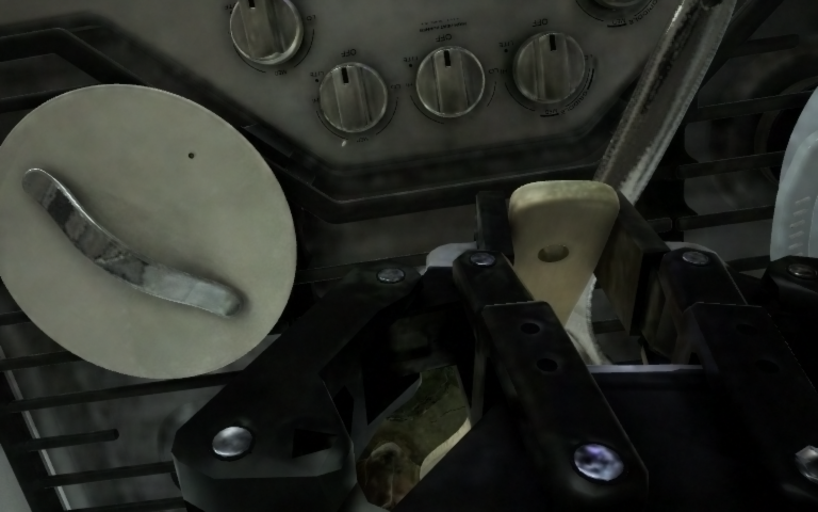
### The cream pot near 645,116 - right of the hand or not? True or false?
true

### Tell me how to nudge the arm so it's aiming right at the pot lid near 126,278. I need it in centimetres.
21 centimetres left and 12 centimetres down should do it.

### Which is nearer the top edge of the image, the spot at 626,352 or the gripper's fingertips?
The gripper's fingertips are nearer the top of the image than the spot at 626,352.

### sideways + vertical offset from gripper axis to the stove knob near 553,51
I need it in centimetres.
Translate 4 centimetres right and 0 centimetres up.

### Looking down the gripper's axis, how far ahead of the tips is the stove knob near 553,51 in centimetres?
Around 22 centimetres to go.

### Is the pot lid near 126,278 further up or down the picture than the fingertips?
The pot lid near 126,278 is further down in the picture.

